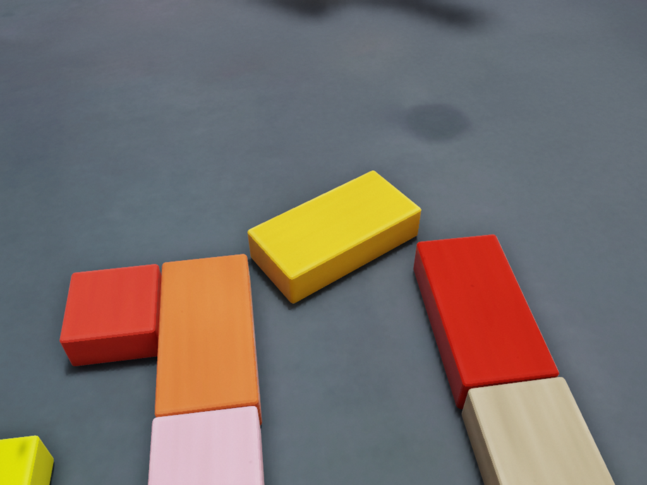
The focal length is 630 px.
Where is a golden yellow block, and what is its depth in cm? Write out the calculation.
Position in the image: (308, 240)
Edges: (262, 271), (403, 193)
Apparent span = sqrt((403 - 262)**2 + (271 - 193)**2) = 161 px
Physical span ~ 6.3 cm
Distance from the camera = focal length * physical span / apparent span = 630 * 6.3 / 161 = 24.7 cm
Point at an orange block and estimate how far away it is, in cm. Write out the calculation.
Position in the image: (223, 343)
Edges: (157, 347), (255, 339)
Apparent span = sqrt((255 - 157)**2 + (347 - 339)**2) = 98 px
Physical span ~ 3.0 cm
Distance from the camera = focal length * physical span / apparent span = 630 * 3.0 / 98 = 19.3 cm
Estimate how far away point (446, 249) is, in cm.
22.6
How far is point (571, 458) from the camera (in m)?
0.170
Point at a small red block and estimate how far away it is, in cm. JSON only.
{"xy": [96, 331], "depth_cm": 20.1}
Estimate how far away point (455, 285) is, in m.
0.214
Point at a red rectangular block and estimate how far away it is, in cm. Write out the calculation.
Position in the image: (465, 297)
Edges: (432, 328), (524, 297)
Apparent span = sqrt((524 - 432)**2 + (328 - 297)**2) = 97 px
Physical span ~ 3.2 cm
Distance from the camera = focal length * physical span / apparent span = 630 * 3.2 / 97 = 20.8 cm
